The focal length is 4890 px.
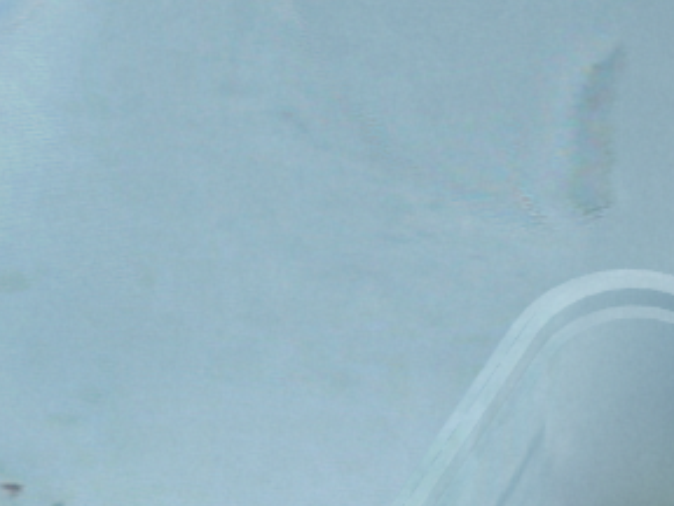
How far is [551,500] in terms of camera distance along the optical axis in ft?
2.239

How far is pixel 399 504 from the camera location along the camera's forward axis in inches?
25.76

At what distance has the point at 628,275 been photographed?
2.214 feet

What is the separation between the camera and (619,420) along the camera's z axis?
2.254 ft

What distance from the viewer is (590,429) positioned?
0.686 meters

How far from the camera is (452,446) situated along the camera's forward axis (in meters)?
0.657

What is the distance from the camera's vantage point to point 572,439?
2.242 ft

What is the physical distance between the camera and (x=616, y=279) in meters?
0.675
